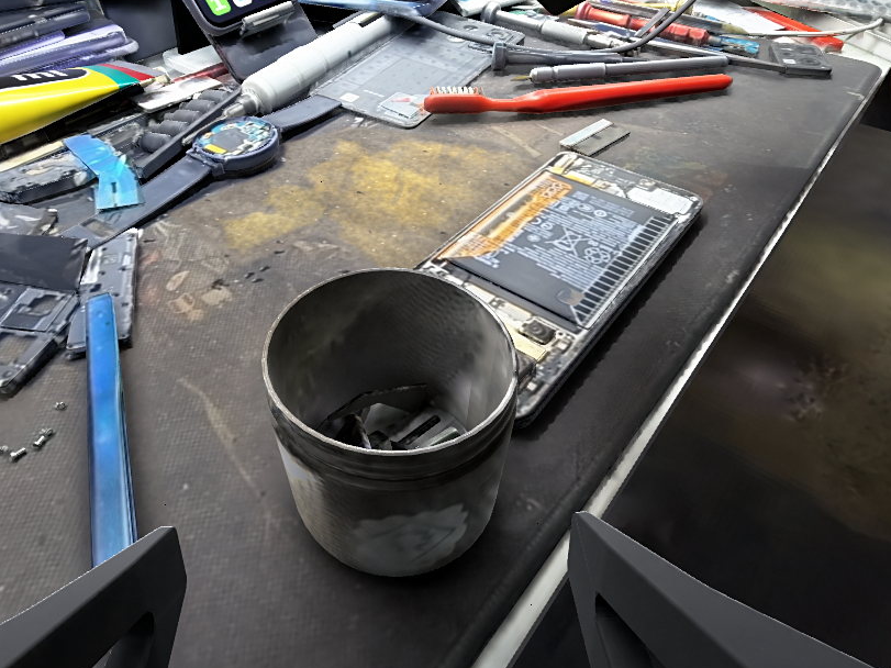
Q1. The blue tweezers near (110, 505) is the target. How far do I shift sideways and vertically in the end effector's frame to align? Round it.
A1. left 7 cm / down 2 cm

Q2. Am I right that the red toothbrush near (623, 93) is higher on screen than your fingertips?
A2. yes

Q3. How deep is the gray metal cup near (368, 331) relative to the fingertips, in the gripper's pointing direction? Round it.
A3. approx. 7 cm

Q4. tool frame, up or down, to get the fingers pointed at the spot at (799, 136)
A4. up

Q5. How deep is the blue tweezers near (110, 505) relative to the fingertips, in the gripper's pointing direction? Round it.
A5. approx. 4 cm

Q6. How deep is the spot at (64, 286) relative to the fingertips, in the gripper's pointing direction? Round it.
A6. approx. 13 cm

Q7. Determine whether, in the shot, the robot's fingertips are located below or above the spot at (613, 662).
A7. above

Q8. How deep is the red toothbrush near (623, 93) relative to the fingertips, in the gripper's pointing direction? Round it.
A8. approx. 27 cm

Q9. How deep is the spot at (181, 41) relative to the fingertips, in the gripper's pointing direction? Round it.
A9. approx. 34 cm

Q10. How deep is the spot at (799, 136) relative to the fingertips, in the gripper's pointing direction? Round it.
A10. approx. 24 cm

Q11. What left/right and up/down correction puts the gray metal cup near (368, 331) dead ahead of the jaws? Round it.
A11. left 0 cm / up 2 cm

